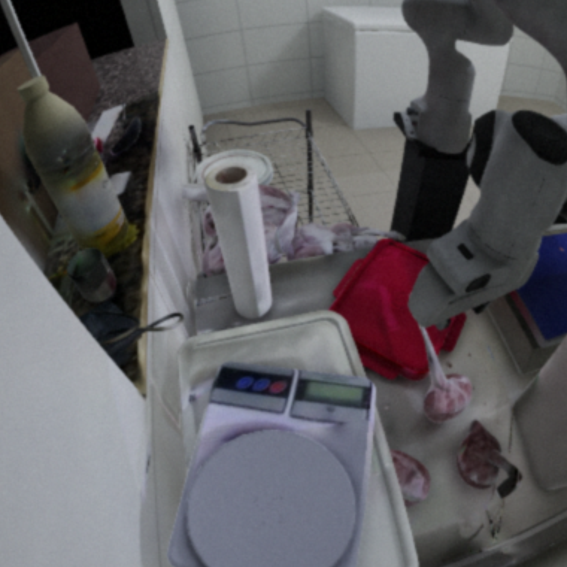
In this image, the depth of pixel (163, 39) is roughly 133.7 cm.
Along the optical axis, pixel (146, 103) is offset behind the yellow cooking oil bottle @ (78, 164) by 46.1 cm.
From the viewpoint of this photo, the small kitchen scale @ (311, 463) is 28.6 cm away.
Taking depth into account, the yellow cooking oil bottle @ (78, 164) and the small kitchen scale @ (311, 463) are 40.3 cm apart.
